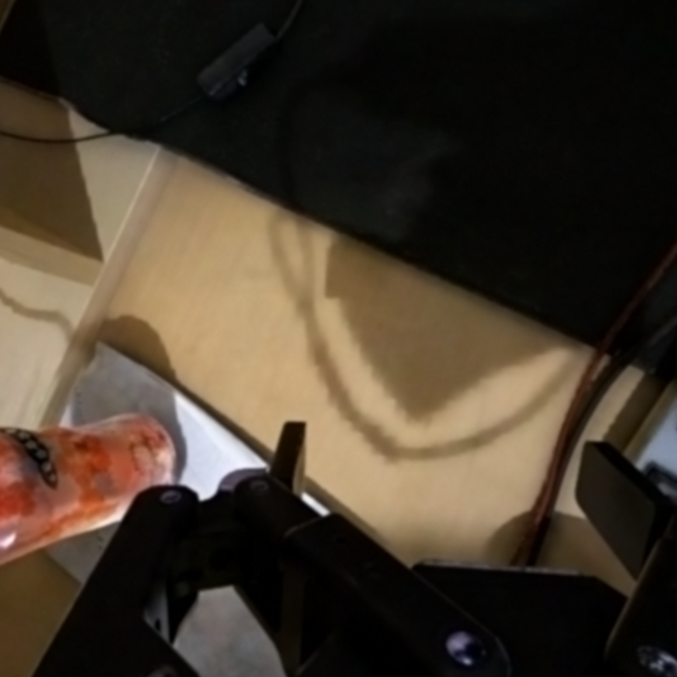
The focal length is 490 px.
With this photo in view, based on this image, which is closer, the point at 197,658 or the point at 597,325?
the point at 597,325

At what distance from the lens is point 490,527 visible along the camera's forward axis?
0.826ft

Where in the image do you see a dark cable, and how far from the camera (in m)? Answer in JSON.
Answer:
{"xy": [646, 342], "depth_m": 0.232}

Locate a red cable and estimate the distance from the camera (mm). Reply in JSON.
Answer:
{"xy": [538, 518], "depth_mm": 238}

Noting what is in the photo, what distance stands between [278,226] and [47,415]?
222mm

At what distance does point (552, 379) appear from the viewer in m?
0.25

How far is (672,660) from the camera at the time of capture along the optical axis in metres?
0.07

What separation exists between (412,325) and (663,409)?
0.410 feet

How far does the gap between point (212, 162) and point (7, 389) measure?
9.04 inches

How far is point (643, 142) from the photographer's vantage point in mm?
249

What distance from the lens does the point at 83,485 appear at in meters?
0.24

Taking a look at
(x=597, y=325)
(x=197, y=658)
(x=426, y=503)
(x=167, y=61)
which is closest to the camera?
(x=597, y=325)

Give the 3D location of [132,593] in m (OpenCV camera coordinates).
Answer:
(-0.033, 0.041, 0.079)

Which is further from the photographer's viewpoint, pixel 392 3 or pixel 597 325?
pixel 392 3

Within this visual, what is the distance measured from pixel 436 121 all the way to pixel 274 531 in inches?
10.43

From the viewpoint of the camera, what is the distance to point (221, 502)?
0.374 ft

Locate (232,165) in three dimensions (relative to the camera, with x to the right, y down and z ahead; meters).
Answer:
(-0.073, -0.118, 0.337)

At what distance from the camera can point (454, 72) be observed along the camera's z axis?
29.2cm

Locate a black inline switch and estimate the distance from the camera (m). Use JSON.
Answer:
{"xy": [222, 73], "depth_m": 0.320}

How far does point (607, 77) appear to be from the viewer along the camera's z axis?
0.26 m
